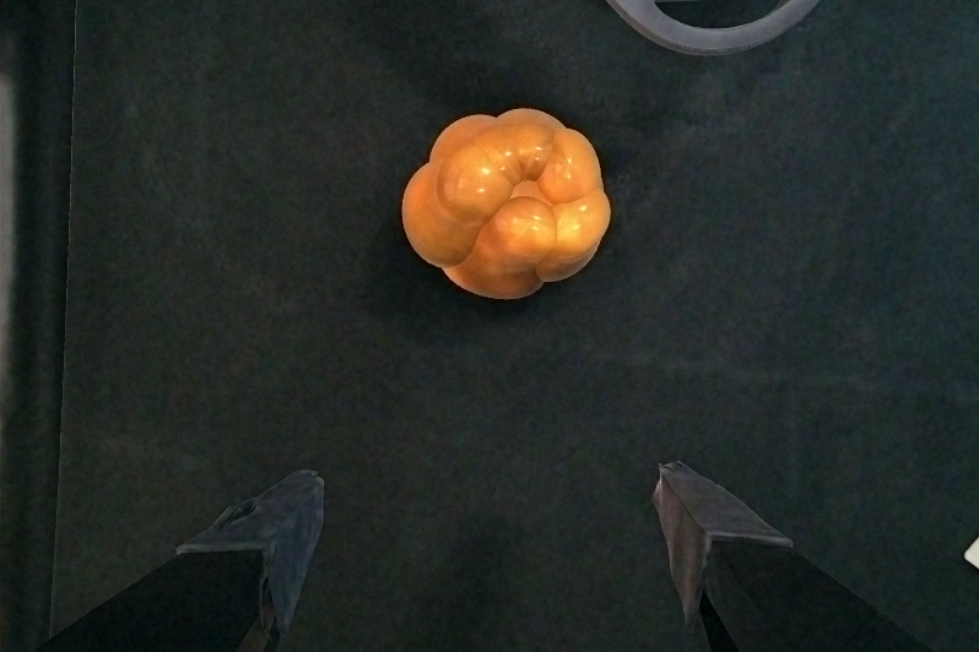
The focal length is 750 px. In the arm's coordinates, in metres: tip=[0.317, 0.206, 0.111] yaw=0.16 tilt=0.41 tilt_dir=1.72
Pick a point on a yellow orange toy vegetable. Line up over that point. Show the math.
Yellow orange toy vegetable: at (493, 181)
Going straight down, the gripper lands at: (493, 361)
Offset right in the picture ~ 0.001 m
Offset up in the picture ~ 0.054 m
Picture right, in the arm's axes = (cos(yaw), sin(yaw)) = (cos(0.16), sin(0.16)) = (0.987, 0.159)
Picture up, in the arm's axes = (-sin(yaw), cos(yaw)) = (-0.159, 0.987)
Move = offset right * picture right + offset up * picture up = 0.001 * (0.987, 0.159) + 0.054 * (-0.159, 0.987) = (-0.008, 0.053) m
Target = tip + move = (0.317, 0.206) + (-0.008, 0.053) = (0.309, 0.259) m
Length of the move = sqrt((-0.008)**2 + 0.053**2) = 0.054 m
Lined up to begin with (within 0.02 m)? 0.054 >= 0.02, so no
